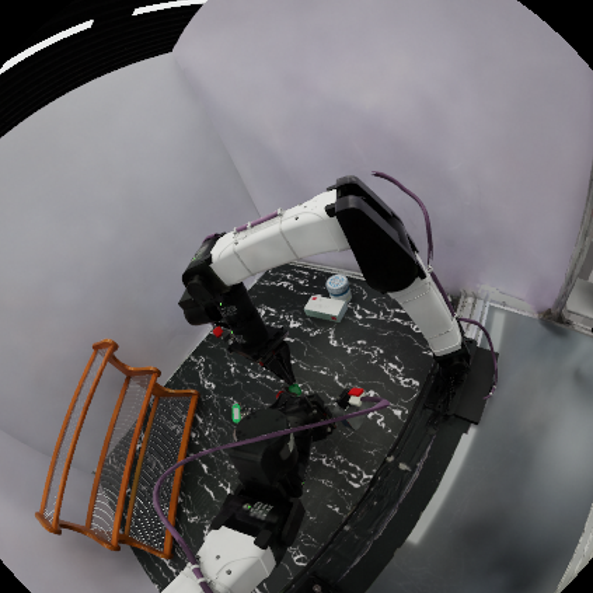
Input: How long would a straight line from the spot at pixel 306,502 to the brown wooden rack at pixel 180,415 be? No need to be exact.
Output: It's about 44 centimetres.
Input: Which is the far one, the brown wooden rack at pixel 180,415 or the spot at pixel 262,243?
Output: It's the brown wooden rack at pixel 180,415.
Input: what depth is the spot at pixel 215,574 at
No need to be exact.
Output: 12 centimetres, roughly.
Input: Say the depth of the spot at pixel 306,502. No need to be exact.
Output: That's 42 centimetres.
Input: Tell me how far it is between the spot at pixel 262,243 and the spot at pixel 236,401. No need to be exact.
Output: ~51 centimetres
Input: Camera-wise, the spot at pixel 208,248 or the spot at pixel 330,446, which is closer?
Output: The spot at pixel 208,248, it seems.
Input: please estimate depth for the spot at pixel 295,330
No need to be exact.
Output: Somewhere near 78 centimetres.
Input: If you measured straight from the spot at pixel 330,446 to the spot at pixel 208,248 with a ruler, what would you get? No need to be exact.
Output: The distance is about 46 centimetres.
